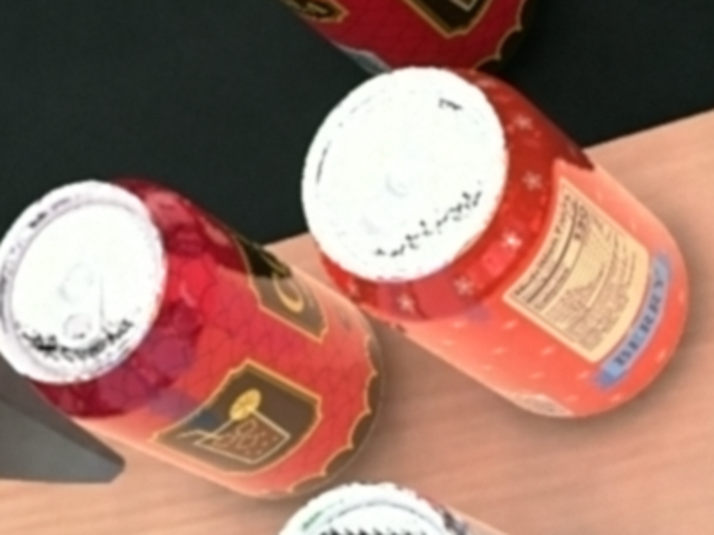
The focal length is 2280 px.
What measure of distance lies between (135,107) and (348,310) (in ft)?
0.569

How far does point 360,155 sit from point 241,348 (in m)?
0.068

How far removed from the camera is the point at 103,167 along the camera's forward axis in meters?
0.803

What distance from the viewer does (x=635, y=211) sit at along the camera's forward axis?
607 millimetres

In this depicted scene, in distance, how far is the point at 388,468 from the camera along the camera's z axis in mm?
668

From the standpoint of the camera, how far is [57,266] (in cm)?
59.3

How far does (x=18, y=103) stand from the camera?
829 mm

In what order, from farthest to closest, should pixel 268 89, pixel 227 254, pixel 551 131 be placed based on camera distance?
1. pixel 268 89
2. pixel 227 254
3. pixel 551 131

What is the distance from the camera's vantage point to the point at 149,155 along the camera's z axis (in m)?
0.795

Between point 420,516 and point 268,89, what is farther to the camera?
point 268,89

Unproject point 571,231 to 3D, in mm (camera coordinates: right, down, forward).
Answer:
(52, -9, 559)

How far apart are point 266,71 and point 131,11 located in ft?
0.215

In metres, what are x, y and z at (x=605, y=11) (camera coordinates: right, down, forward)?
(0.079, -0.082, 0.730)

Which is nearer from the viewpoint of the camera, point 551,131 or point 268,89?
point 551,131

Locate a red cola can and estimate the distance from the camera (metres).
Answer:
(240, 328), 0.596 metres

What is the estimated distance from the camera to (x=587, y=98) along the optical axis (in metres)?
0.723

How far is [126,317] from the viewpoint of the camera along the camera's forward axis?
0.579 meters

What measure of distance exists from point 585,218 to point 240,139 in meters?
0.236

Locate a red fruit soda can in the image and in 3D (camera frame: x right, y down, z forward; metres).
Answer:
[525, 273], at (0.040, 0.001, 0.549)
